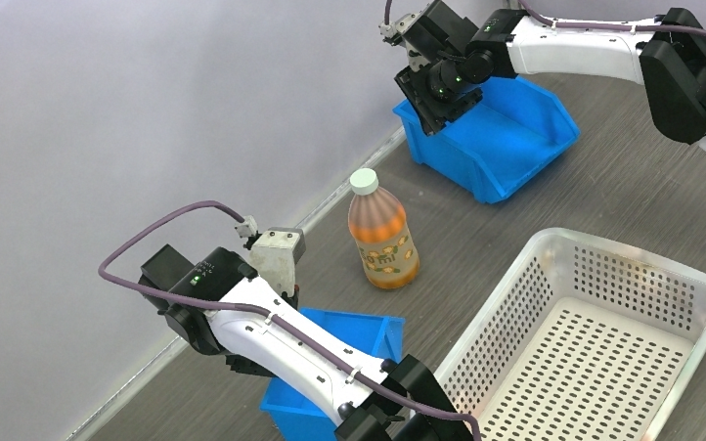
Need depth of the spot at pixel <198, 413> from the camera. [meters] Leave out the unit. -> 1.46
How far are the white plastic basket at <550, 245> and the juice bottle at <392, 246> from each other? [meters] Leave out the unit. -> 0.22
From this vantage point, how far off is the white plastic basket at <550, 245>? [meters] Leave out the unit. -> 1.39
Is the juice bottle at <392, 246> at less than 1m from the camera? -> no
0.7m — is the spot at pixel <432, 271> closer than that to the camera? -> no
